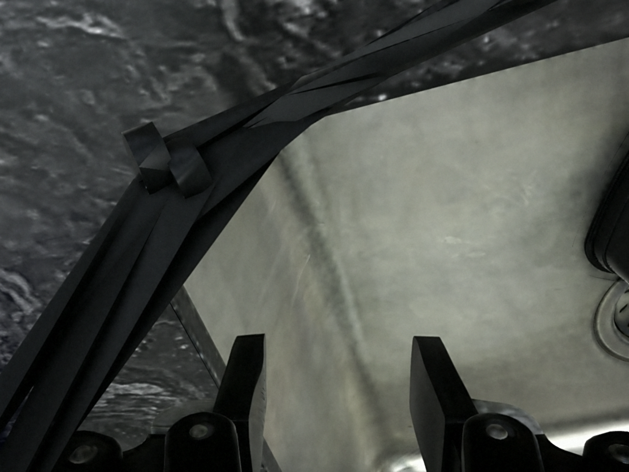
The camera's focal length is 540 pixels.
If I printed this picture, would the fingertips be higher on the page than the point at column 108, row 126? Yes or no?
no

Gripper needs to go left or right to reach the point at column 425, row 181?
right

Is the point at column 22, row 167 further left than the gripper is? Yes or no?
yes

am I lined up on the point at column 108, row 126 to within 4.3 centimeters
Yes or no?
no

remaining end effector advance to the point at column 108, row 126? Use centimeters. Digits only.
2.5

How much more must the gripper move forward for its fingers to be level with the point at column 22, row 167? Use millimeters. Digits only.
28

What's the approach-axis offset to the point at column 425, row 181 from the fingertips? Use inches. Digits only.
7.7

